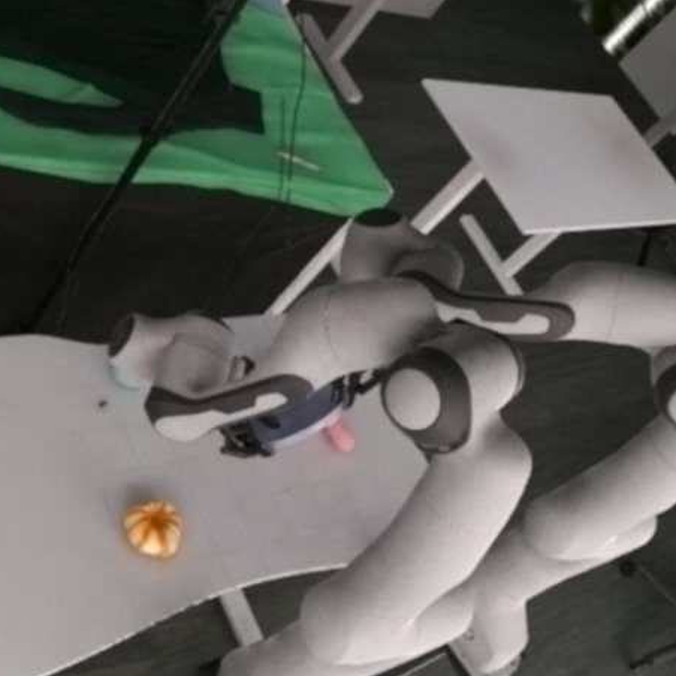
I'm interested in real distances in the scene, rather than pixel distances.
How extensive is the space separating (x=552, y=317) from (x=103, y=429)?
82.1 cm

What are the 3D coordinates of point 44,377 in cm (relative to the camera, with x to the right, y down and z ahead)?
(-52.2, 7.0, 175.9)

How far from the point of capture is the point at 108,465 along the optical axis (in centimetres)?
173.3

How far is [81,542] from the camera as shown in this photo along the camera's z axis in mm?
1616

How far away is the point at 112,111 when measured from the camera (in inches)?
83.18

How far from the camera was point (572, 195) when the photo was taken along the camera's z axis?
10.908 feet

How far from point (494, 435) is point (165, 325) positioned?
491 mm

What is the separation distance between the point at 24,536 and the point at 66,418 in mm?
248

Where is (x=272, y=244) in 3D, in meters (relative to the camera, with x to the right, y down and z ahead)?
(-0.166, -0.236, 2.562)

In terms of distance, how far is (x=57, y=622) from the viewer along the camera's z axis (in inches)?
59.55

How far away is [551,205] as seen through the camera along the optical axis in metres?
3.20

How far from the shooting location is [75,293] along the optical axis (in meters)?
2.38

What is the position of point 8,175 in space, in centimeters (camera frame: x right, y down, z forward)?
(-64.1, -31.6, 192.6)

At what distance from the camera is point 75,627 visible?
60.08 inches

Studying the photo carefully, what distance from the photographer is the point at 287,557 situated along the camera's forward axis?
1.85 m
